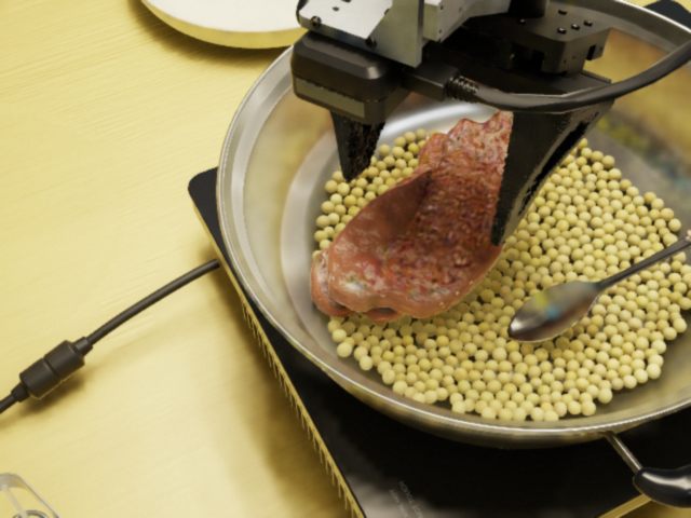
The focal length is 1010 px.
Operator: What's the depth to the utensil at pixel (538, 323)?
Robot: roughly 49 cm
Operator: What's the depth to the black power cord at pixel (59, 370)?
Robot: roughly 53 cm
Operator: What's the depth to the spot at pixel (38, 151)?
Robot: roughly 67 cm
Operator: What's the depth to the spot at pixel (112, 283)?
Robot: roughly 60 cm
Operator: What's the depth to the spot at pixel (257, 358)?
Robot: roughly 56 cm
